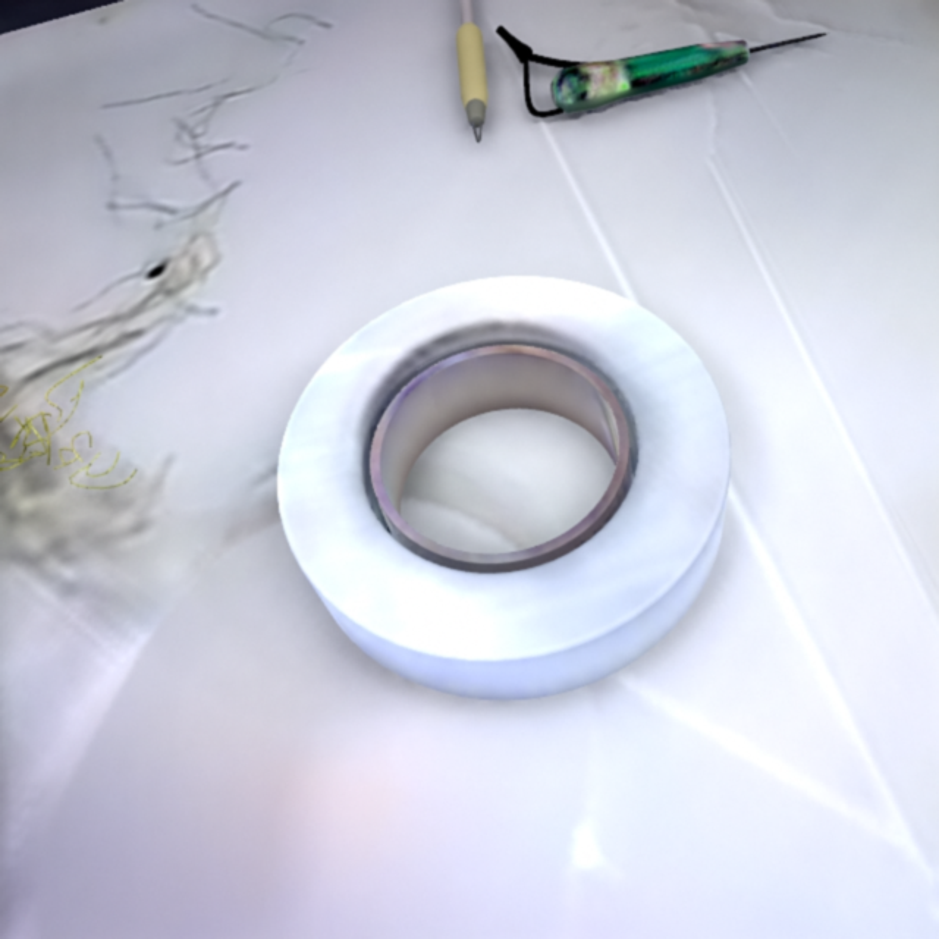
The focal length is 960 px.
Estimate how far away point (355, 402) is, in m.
0.319
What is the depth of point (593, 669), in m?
0.281
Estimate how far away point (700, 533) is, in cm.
27.4
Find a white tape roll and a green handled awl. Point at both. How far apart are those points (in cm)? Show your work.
White tape roll: pixel (413, 581), depth: about 28.1 cm
Green handled awl: pixel (594, 84), depth: about 41.6 cm
Gap across the image: about 21.2 cm
Depth gap = 41.6 - 28.1 = 13.5 cm
Total distance = sqrt(gap across the image^2 + depth gap^2) = sqrt(21.2^2 + 13.5^2) = 25.1 cm
